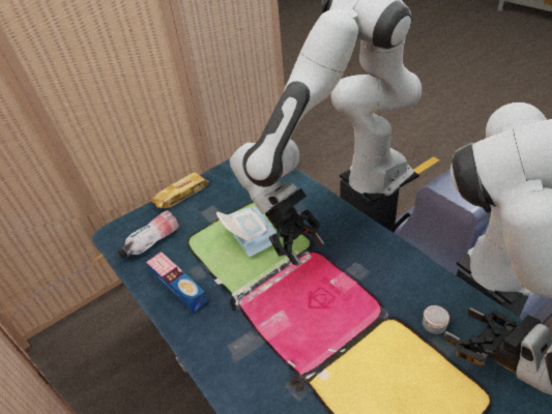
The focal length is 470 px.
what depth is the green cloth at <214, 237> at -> 1.47 m.
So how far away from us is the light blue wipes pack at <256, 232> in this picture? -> That's 1.43 m.
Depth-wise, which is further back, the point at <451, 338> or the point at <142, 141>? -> the point at <142, 141>
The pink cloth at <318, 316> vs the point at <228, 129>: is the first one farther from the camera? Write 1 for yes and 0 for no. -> 0
